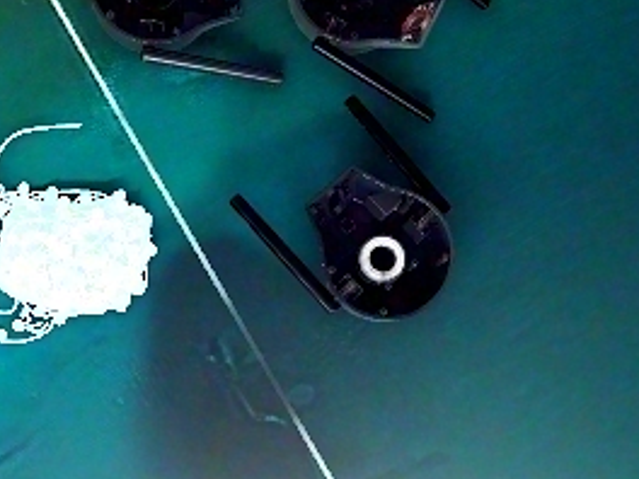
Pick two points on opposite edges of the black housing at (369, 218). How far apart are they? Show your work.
Physical size ≈ 14.9 cm
Edges: (298, 280), (423, 173)
Size in the image = sqrt((423 - 298)^2 + (280 - 173)^2) = 165 px
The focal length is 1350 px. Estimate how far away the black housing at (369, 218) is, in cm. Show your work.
Distance from the camera = focal length * physical size / size in the image = 1350 * 14.9 / 165 = 121.9 cm
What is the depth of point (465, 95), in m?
1.274
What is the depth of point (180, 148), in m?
1.235
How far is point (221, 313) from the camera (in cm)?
123.0
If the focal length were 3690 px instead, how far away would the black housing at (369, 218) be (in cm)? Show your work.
Distance from the camera = focal length * physical size / size in the image = 3690 * 14.9 / 165 = 333.2 cm
